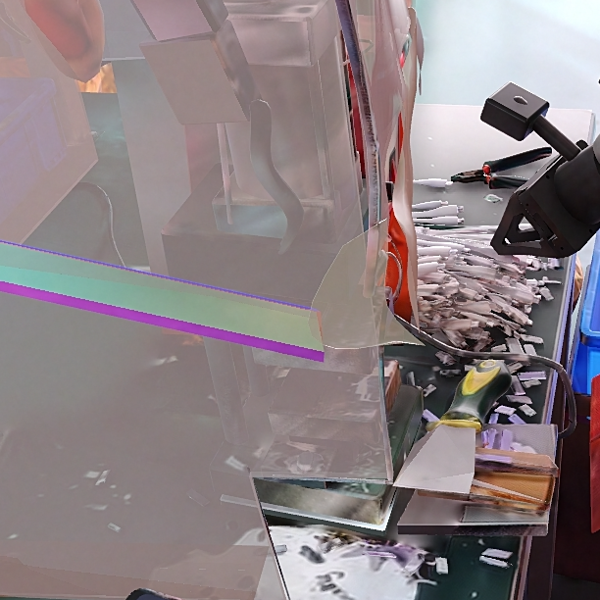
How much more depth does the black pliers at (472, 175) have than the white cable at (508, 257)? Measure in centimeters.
approx. 21 cm
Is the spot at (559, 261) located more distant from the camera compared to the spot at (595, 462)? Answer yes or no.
yes
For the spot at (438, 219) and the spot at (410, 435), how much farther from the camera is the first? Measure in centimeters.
approx. 28 cm
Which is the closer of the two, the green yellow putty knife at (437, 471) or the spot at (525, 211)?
the green yellow putty knife at (437, 471)
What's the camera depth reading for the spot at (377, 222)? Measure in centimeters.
approx. 47 cm
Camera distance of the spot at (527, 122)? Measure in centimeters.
approx. 80 cm
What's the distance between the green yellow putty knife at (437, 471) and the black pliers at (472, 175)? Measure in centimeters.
approx. 49 cm
